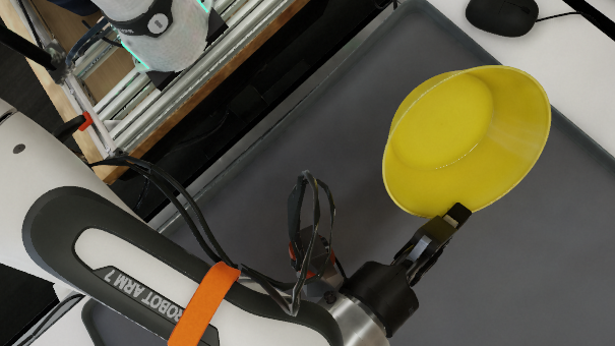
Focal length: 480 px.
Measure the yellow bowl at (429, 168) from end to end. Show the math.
True size: about 17.2 cm
Edge pixels: (383, 154), (549, 127)
Apparent size = sqrt((549 - 383)^2 + (154 - 127)^2) = 168 px
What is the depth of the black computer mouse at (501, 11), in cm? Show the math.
True size: about 9.9 cm
Edge pixels: (468, 2), (535, 21)
Apparent size = sqrt((535 - 468)^2 + (21 - 2)^2) = 70 px
Depth = focal length * true size / apparent size = 480 * 9.9 / 70 = 67.9 cm
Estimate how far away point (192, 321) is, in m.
0.327
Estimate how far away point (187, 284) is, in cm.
33.2
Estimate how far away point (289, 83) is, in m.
1.526
